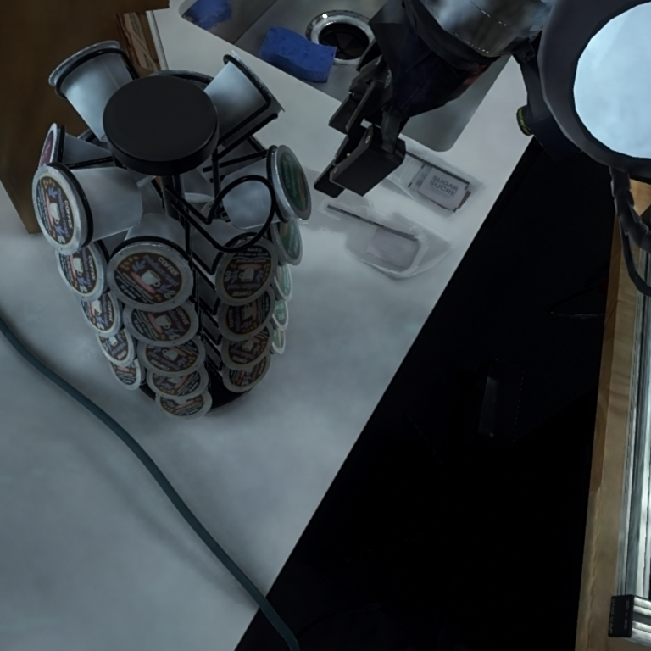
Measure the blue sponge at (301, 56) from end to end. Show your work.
Actual size ≈ 11.6 cm
Edges: (263, 42), (331, 67)
Size in pixels = √((331 - 263)² + (67 - 42)²) = 72 px
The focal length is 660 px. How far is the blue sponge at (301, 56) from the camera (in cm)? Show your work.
Distance = focal length × actual size / size in pixels = 660 × 11.6 / 72 = 106.3 cm
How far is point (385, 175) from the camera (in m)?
0.452
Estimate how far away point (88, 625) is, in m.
0.572
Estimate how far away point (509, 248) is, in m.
1.825
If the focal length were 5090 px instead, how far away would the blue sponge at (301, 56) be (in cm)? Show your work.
Distance = focal length × actual size / size in pixels = 5090 × 11.6 / 72 = 820.1 cm
